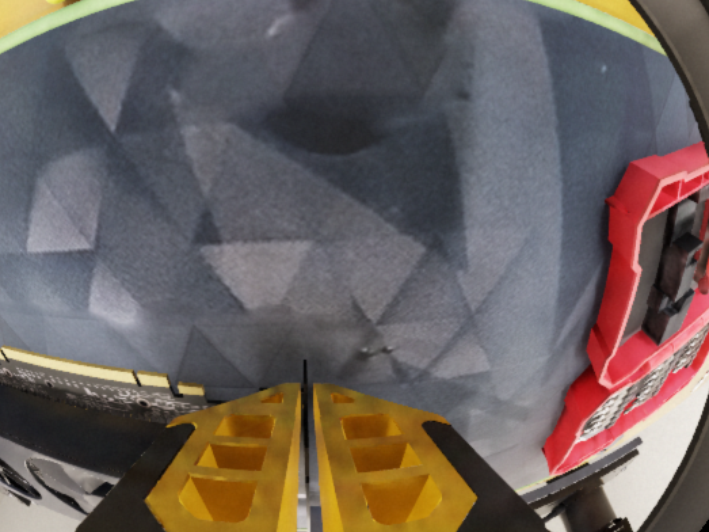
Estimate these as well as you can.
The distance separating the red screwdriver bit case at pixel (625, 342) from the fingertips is 14 cm.
